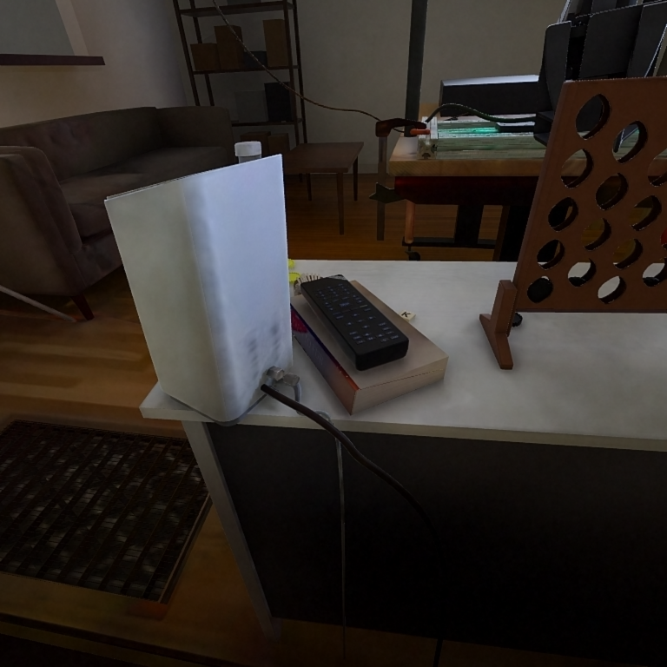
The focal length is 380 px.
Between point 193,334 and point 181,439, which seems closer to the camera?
point 193,334

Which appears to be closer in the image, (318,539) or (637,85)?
(637,85)

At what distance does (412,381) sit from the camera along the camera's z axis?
1.182ft

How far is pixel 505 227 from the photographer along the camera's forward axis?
81.3 centimetres

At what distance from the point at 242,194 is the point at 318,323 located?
190 mm

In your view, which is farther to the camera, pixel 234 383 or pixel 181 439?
pixel 181 439

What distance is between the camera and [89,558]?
34.84 inches

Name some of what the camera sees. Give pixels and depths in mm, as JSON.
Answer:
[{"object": "white router", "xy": [199, 242], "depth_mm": 243}, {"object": "brown game rack", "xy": [564, 297], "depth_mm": 382}, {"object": "black remote", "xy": [372, 341], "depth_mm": 349}]

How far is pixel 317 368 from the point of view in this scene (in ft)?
1.314

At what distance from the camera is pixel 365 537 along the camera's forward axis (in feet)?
1.528

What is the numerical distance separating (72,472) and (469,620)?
109.2 cm

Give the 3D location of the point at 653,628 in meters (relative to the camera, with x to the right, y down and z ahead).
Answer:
(0.433, 0.399, 0.510)

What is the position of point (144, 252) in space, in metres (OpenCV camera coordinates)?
(-0.135, -0.058, 0.269)

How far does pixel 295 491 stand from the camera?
42.7 cm

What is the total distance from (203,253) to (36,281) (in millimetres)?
1801

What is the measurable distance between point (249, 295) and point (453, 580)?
1.545ft

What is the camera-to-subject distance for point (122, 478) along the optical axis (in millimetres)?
1060

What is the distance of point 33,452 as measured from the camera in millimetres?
1153
